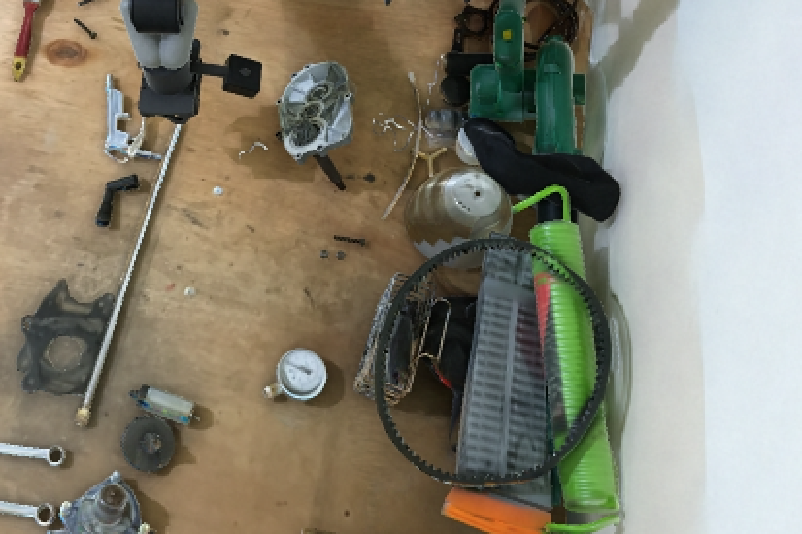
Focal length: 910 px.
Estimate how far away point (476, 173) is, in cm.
114.1
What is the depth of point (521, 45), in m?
1.139
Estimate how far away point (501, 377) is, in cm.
102.8
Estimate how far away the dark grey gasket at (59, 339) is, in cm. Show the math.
True size ≈ 11.5 cm
Endpoints: (44, 389), (72, 297)
Size in pixels = √((72 - 44)² + (389 - 297)²) = 96 px
Depth = focal length · true size / size in pixels = 910 · 11.5 / 96 = 109.0 cm
